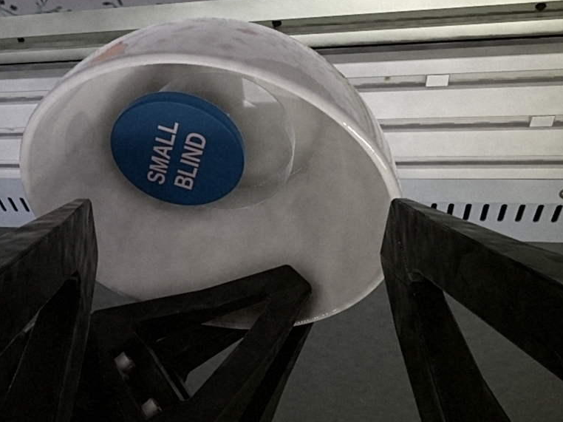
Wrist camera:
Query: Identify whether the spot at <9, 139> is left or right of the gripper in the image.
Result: left
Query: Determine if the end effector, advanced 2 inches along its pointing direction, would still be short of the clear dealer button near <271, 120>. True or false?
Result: true
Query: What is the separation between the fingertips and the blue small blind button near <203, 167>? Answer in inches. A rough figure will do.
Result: around 4 inches
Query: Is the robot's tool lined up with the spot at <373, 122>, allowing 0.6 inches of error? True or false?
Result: false
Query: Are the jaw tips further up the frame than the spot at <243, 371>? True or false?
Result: true
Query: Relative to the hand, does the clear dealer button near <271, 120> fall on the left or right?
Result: right
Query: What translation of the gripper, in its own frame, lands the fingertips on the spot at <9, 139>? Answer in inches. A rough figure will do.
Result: 6 inches left, 5 inches down and 11 inches forward
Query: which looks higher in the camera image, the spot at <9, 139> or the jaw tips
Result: the spot at <9, 139>
